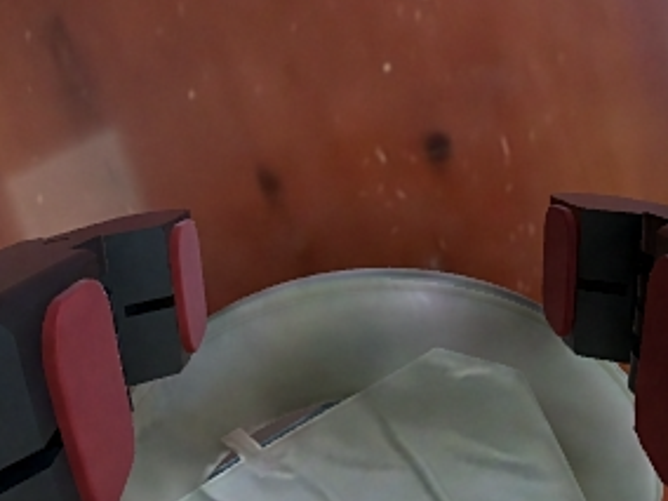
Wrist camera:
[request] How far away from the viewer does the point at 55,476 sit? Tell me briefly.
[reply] Its depth is about 0.063m.
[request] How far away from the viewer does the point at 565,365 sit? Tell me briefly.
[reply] Its depth is about 0.171m.
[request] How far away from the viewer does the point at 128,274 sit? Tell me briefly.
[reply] Its depth is about 0.129m.
